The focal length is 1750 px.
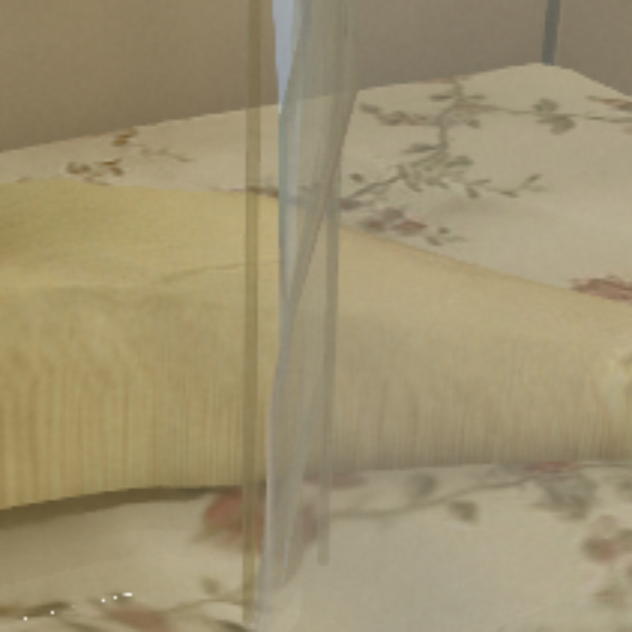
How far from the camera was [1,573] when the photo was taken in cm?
35.4

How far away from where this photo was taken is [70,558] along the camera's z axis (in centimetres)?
36.0

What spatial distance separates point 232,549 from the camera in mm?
364

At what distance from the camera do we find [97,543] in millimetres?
364

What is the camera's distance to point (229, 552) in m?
0.363

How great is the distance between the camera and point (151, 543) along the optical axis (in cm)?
36.5
